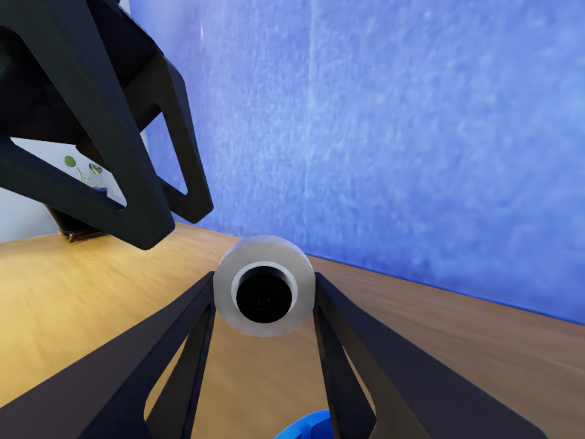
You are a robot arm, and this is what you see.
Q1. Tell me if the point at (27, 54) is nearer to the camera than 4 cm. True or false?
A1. False.

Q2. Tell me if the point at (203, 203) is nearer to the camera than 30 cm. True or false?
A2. True.

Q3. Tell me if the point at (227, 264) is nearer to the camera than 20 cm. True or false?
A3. True.

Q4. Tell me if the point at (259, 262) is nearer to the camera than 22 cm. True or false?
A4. True.

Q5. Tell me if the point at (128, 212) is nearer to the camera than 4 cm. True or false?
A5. False.

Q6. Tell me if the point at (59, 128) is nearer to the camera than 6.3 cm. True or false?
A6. False.

